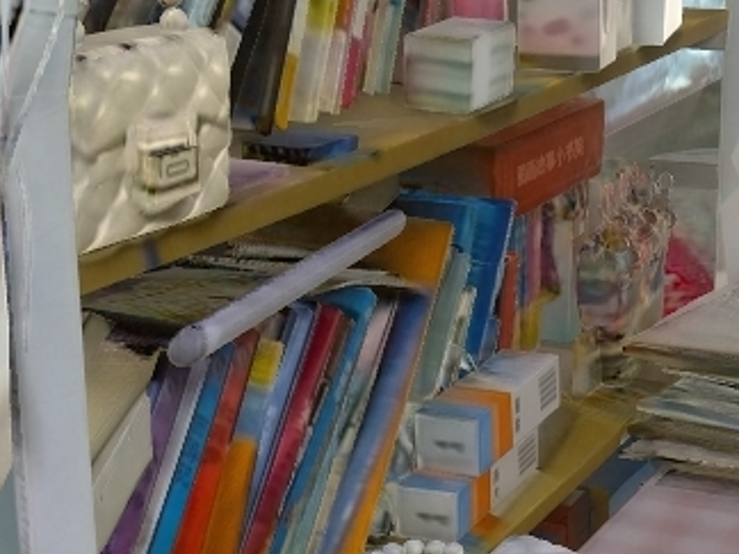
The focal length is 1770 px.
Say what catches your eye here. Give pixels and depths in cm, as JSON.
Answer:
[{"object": "medicine carton", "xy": [466, 413], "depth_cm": 114.3}, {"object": "white pen pot", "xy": [648, 3], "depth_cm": 124.7}]

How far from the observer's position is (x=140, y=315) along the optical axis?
968 mm

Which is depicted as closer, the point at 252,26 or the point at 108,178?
the point at 108,178

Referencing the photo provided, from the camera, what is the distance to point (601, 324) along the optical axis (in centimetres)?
138.1

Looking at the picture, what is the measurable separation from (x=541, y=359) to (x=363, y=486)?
0.211 meters

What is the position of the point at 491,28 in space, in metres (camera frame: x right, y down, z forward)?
(0.072, -0.147, 1.047)

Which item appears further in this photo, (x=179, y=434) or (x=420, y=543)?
(x=420, y=543)

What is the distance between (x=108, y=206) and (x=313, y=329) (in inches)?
13.42

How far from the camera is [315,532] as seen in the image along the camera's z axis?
42.58 inches

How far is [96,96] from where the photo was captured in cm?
69.4

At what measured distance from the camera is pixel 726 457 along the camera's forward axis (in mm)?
1281

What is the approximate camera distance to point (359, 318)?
1.074 m

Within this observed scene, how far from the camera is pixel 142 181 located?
727 millimetres

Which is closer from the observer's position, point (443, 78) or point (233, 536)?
point (233, 536)

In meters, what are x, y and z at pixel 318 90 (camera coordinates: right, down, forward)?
(-0.029, -0.107, 1.012)

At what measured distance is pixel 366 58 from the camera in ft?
3.527

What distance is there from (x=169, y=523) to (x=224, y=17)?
26.5 cm

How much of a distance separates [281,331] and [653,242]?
1.619ft
